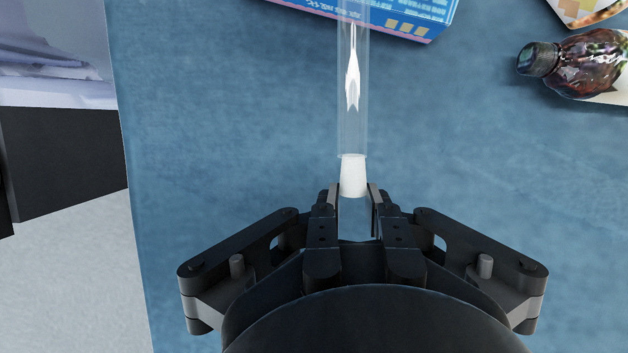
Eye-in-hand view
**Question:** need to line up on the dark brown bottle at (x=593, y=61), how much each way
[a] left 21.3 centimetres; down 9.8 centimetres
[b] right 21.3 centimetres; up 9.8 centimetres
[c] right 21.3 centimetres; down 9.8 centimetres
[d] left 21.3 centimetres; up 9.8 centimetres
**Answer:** [b] right 21.3 centimetres; up 9.8 centimetres

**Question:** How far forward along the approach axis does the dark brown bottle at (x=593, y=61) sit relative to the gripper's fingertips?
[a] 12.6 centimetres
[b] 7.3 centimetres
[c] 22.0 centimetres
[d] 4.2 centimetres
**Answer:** [b] 7.3 centimetres

